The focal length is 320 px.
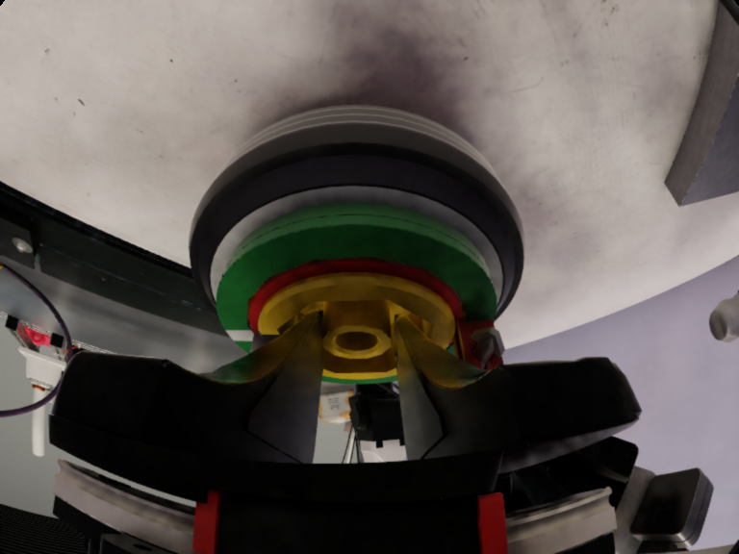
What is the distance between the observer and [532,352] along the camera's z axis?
647 millimetres

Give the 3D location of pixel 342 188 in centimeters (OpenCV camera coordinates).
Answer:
(-0.8, -2.7, 9.4)

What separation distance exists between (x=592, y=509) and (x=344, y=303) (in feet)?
0.37

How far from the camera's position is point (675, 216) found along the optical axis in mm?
220

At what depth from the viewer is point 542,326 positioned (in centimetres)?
49.7

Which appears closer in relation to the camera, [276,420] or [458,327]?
[276,420]

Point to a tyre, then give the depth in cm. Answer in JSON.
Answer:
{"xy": [405, 144], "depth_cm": 9.0}

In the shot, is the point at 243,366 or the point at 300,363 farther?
the point at 300,363

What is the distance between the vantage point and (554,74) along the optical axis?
11.8cm

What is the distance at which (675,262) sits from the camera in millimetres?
314

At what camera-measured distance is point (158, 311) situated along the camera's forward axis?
13.15 inches

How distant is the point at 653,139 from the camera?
14.3 centimetres

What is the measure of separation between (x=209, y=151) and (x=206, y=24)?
0.07 metres

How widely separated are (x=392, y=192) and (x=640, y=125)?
189 millimetres

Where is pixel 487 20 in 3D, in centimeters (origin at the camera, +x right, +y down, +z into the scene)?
(5.1, -11.1, 9.8)

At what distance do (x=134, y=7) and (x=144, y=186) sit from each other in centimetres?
11.9

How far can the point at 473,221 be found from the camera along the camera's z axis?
10.5cm

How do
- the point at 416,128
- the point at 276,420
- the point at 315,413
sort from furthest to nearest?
the point at 315,413, the point at 416,128, the point at 276,420
